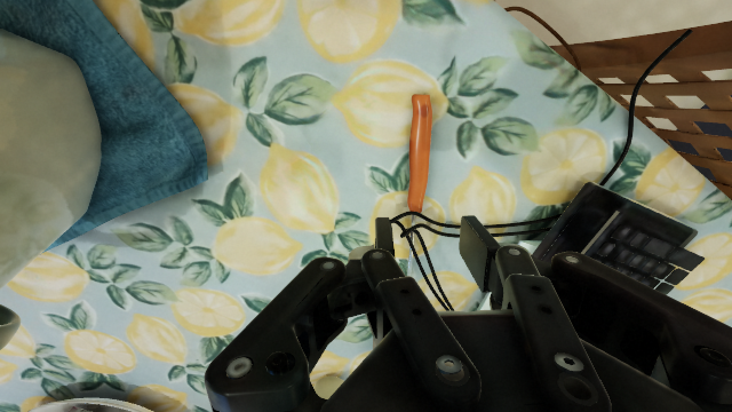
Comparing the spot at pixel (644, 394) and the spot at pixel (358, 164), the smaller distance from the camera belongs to the spot at pixel (644, 394).
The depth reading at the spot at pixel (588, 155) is 28.9 cm.
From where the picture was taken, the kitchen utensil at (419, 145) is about 26.9 cm away.
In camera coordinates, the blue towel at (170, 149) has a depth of 27.0 cm.
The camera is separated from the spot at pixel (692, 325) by 8.4 cm.
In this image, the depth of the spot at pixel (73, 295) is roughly 34.4 cm.
